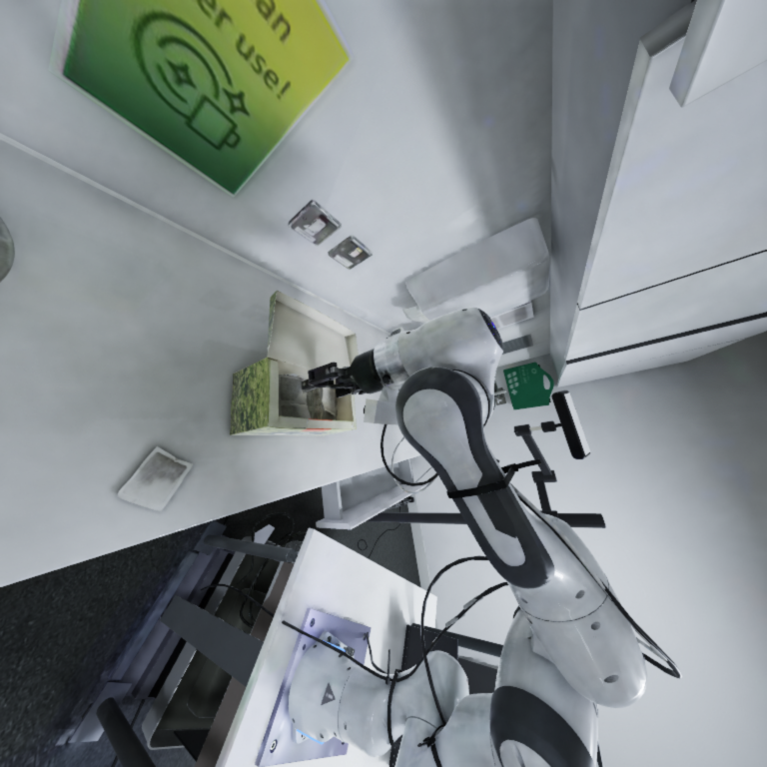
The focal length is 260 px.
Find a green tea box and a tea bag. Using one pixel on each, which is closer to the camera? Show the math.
Green tea box: pixel (300, 324), depth ≈ 56.8 cm
Tea bag: pixel (165, 472), depth ≈ 40.4 cm
Depths: 40.4 < 56.8
Closer: tea bag
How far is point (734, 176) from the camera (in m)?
0.26
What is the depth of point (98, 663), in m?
0.84
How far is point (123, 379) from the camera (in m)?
0.40
